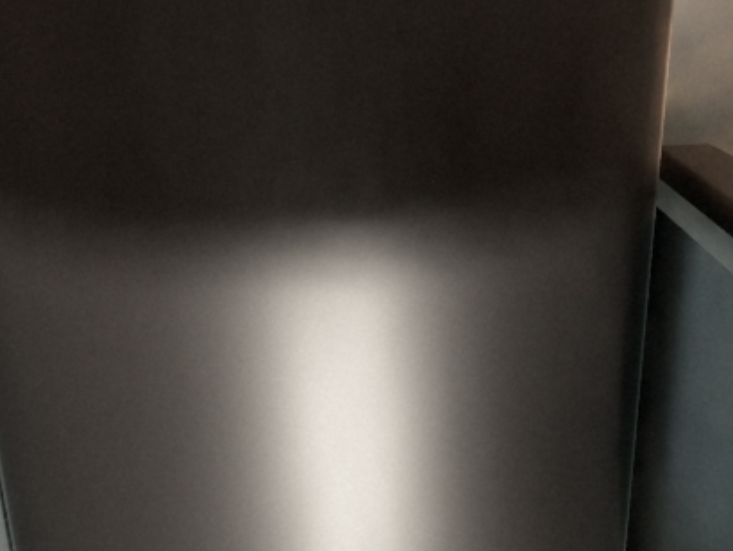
What is the distance between the camera and the point at (242, 172)? Measure in inches. A rough figure will do. Number only. Answer: 2
What is the distance between the camera and the point at (109, 210)? Measure in inches. A rough figure will do. Number only. Answer: 2
What is the distance between the camera and the point at (399, 138)? Measure in inches. A rough figure will do. Number only. Answer: 2
